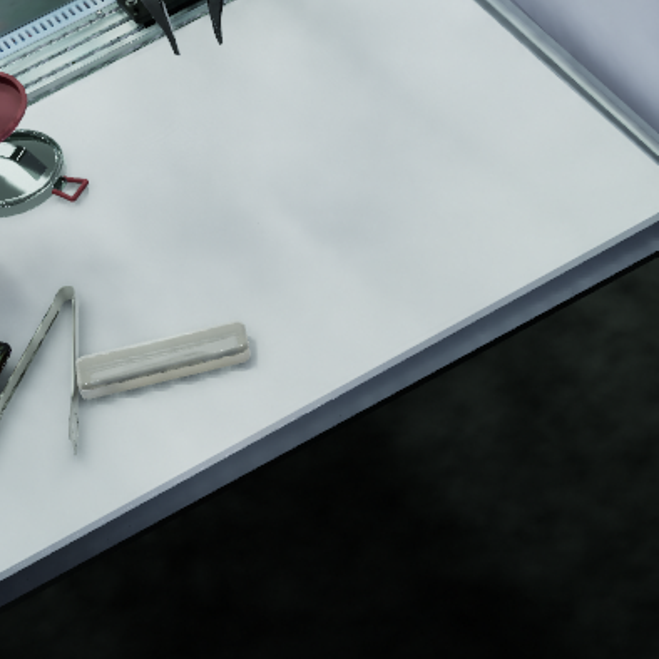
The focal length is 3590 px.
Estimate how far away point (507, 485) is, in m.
4.95
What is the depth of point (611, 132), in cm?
431.3
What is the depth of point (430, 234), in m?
4.25
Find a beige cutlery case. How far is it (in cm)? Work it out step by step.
Position in the image: (154, 365)
Edges: (77, 379), (247, 339)
Apparent size = sqrt((247 - 77)^2 + (379 - 339)^2) = 175 px
Actual size ≈ 20.3 cm
Depth = focal length * actual size / apparent size = 3590 * 20.3 / 175 = 416.4 cm
